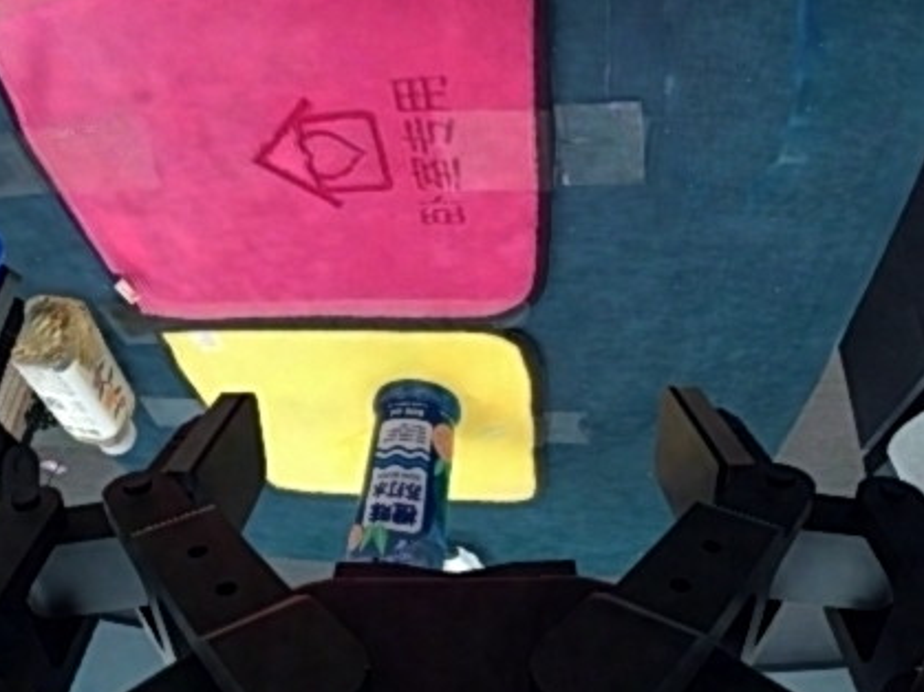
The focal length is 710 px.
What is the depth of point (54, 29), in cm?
28.6
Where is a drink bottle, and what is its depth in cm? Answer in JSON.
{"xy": [82, 360], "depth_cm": 48.8}
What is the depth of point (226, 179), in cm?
37.4
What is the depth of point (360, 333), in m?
0.492
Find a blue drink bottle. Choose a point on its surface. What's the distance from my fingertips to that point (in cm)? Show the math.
Where the fingertips would meet: at (459, 419), depth ~ 15.4 cm
Blue drink bottle: at (426, 419), depth ~ 52.1 cm
Forward = object depth - fingertip depth = 52.1 - 15.4 = 36.7 cm
Right of the fingertips ~ -2.9 cm
Down from the fingertips ~ 2.0 cm
Distance = sqrt(forward**2 + right**2 + down**2) = sqrt(36.7**2 + (-2.9)**2 + 2.0**2) = 36.9 cm
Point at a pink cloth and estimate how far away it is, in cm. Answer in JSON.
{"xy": [323, 139], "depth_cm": 34.8}
